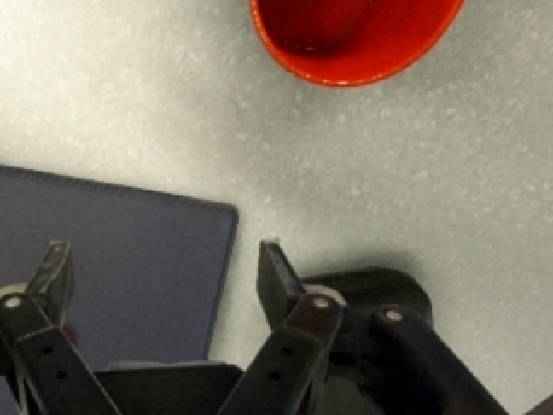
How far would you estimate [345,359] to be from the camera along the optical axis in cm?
12.9

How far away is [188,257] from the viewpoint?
31.0cm

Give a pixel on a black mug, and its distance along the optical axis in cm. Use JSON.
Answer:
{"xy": [352, 19], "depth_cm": 26.7}

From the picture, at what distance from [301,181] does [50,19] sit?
0.201 metres

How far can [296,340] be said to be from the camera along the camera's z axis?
106mm

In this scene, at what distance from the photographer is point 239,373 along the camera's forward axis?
102 millimetres

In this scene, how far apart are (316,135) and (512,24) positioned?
12.4 centimetres

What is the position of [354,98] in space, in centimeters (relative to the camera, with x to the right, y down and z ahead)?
(4.1, -7.1, 29.6)

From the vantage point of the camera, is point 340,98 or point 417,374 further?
point 340,98

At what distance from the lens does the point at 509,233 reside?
0.354 m

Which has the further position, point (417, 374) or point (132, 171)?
point (132, 171)

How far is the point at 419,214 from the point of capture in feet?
1.106

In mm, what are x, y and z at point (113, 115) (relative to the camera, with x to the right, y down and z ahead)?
(-115, -64, 270)

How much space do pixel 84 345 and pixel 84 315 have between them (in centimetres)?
2.8

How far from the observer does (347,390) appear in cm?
31.7

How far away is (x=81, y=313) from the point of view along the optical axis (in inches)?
12.01

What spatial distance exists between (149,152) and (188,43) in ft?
0.254
